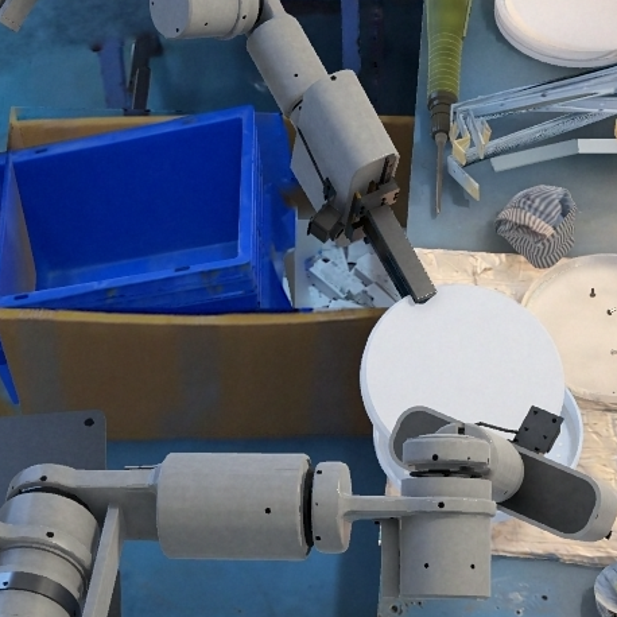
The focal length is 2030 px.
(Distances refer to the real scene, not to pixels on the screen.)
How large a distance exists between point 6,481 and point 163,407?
0.38 meters

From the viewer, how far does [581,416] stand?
68.83 inches

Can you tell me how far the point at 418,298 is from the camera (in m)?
1.70

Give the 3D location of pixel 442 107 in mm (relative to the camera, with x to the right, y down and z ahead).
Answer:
(131, -196, 1977)

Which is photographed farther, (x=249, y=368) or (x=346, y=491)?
(x=249, y=368)

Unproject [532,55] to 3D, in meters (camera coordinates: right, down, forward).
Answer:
(0.227, -0.255, 2.049)

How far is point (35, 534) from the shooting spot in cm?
131.0

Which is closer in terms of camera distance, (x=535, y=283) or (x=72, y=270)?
(x=535, y=283)

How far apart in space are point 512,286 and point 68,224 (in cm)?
110.0

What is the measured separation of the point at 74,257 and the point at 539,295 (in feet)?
3.81

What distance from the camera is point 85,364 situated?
8.590ft

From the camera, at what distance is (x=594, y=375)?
5.804 ft

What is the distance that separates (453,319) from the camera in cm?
170.2

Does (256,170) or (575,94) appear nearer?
(575,94)

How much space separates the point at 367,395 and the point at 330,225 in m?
0.15

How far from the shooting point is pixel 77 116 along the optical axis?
2777 mm

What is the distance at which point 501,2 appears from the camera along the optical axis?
2086 millimetres

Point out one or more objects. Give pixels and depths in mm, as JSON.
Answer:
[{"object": "bent metal bracket", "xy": [577, 94], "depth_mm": 1943}]
